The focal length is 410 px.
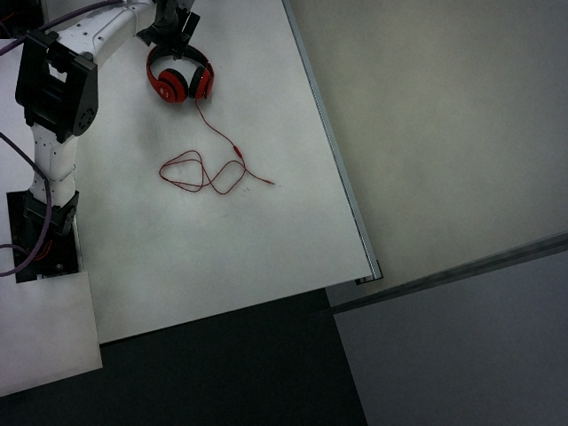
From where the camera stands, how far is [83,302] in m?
0.86

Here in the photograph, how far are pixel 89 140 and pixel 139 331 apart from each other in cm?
47.5

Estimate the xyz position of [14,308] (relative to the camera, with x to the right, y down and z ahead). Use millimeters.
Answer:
(-541, 192, 820)

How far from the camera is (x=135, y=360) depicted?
5.057 feet

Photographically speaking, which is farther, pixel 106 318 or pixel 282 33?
pixel 282 33

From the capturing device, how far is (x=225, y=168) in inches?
42.93

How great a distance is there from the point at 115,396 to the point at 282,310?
72.2 centimetres

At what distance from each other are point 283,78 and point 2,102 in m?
0.74

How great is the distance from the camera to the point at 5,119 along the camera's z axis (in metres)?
0.94

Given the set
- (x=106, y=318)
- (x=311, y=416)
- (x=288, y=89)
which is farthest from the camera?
(x=311, y=416)

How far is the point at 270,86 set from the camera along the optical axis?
123.3 cm

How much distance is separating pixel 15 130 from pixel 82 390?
0.98m

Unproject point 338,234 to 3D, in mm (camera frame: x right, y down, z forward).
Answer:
(152, 60, 1134)

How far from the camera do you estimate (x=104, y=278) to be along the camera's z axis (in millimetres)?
900

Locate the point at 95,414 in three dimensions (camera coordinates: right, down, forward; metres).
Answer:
(-0.668, 0.712, 1.444)

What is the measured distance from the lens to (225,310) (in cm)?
96.3

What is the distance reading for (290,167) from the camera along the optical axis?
1.16m

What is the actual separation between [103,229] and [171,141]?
0.29 meters

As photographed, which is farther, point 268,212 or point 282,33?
point 282,33

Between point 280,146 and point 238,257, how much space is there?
35.5 cm

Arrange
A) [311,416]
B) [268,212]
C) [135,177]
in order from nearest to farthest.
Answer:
[135,177] < [268,212] < [311,416]

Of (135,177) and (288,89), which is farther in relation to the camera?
(288,89)

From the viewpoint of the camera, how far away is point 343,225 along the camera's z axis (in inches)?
45.26
